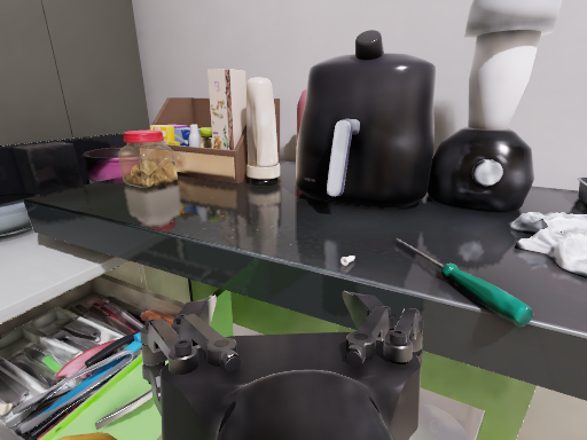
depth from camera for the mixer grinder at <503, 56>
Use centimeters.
Somewhere near 53.0 centimeters.
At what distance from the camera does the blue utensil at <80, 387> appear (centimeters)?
Somewhere near 51.0 centimeters.
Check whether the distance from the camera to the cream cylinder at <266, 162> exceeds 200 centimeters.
Nope
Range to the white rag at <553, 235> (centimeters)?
43.8 centimeters.
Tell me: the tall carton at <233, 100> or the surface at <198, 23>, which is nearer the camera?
The tall carton at <233, 100> is in front.
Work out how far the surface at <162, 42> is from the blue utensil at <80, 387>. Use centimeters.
The distance is about 106.8 centimeters.
